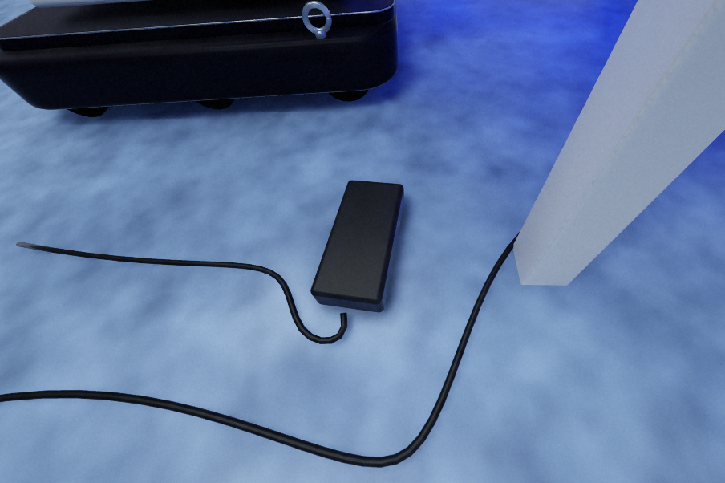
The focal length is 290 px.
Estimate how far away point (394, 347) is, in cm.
29.2
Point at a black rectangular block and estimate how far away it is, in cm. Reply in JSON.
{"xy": [350, 247], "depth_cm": 32.2}
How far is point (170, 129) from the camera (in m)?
0.531
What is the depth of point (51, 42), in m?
0.466
